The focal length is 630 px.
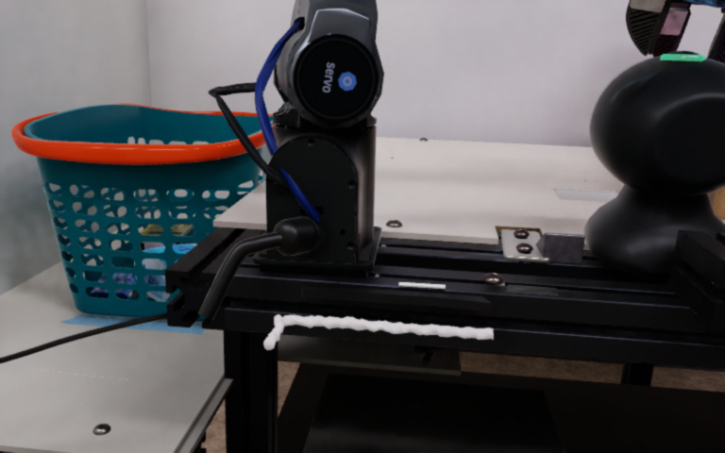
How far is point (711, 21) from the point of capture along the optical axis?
0.986 metres

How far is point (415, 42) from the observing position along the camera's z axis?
1.038m

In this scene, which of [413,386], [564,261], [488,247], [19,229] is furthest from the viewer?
[19,229]

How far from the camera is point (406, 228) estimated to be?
0.516 m

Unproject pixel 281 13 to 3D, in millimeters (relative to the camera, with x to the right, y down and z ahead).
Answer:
(-134, -354, 1048)

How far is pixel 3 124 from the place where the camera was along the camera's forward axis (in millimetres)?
718

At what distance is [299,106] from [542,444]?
401mm

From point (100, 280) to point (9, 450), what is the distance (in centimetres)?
28.5

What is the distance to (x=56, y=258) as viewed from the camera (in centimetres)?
84.0

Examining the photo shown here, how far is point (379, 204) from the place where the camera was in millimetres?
597

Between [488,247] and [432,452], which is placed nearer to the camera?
[488,247]

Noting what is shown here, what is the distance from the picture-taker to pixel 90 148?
1.935ft

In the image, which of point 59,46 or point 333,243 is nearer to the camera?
point 333,243

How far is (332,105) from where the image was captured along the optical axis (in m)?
0.389

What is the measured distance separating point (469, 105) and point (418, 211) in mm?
534

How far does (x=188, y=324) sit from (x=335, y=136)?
0.160 m

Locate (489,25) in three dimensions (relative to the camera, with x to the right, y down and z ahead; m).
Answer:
(0.205, -0.324, 1.020)
